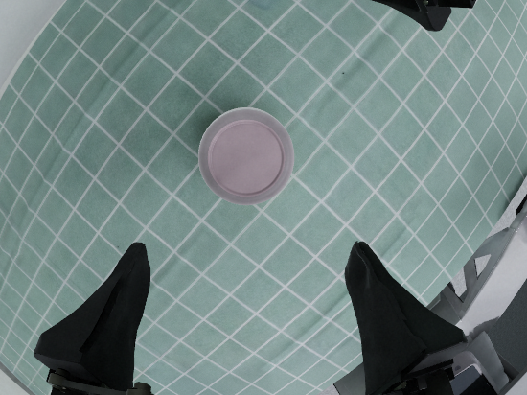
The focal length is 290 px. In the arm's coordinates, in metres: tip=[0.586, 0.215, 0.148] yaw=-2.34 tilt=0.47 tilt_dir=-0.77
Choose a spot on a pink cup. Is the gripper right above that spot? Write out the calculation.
Pink cup: at (236, 140)
Where the gripper would land: (248, 195)
Gap right in the image ~ -0.009 m
Gap up in the image ~ 0.055 m
Image right, in the arm's axes = (cos(yaw), sin(yaw)) = (cos(-2.34), sin(-2.34)) = (-0.696, -0.718)
Image up, in the arm's axes = (-sin(yaw), cos(yaw)) = (0.718, -0.696)
Move = gap right * image right + gap up * image up = -0.009 * (-0.696, -0.718) + 0.055 * (0.718, -0.696) = (0.046, -0.032) m
Target = tip + move = (0.586, 0.215) + (0.046, -0.032) = (0.632, 0.183) m
Distance to move = sqrt(0.046**2 + (-0.032)**2) = 0.056 m
Lined up (within 0.02 m)? 0.056 >= 0.02, so no
